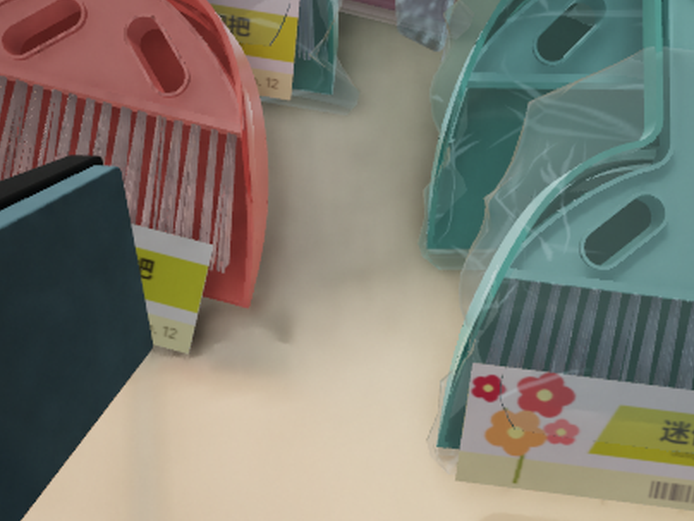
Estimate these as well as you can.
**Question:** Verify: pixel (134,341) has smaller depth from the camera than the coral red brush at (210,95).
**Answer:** yes

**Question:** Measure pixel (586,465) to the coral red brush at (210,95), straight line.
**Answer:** approx. 6.9 inches

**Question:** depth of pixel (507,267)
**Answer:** approx. 6.3 inches

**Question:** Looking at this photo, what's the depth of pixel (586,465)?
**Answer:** approx. 6.5 inches

